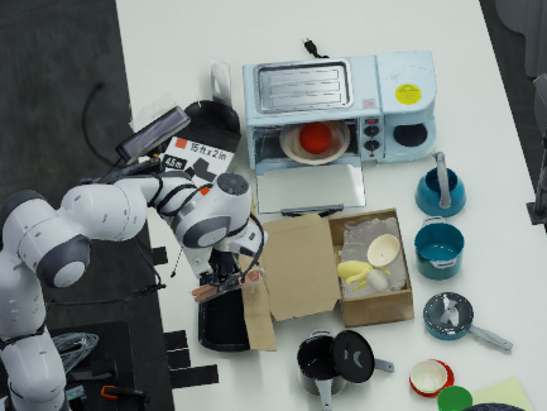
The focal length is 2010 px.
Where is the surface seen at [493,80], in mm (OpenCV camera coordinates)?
(541, -308, 4943)

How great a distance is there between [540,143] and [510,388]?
152.6cm

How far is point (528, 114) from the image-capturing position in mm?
5861

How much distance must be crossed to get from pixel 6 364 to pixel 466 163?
1297mm

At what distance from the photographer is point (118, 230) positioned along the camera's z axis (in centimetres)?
393.7

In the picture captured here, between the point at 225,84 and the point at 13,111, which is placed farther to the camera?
the point at 13,111

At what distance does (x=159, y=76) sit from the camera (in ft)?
16.406

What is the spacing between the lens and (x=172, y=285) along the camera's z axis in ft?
15.166

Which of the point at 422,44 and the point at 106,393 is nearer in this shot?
the point at 106,393

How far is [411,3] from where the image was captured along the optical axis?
16.758 ft

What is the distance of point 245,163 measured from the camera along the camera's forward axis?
4.824 metres

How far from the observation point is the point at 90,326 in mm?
4619

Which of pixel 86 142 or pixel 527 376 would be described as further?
pixel 86 142

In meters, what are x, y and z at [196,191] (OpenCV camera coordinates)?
(-0.159, -0.029, 4.135)

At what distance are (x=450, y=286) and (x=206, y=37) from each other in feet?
3.172

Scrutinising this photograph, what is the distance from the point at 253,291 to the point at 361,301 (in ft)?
0.801

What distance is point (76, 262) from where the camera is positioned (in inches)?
151.27
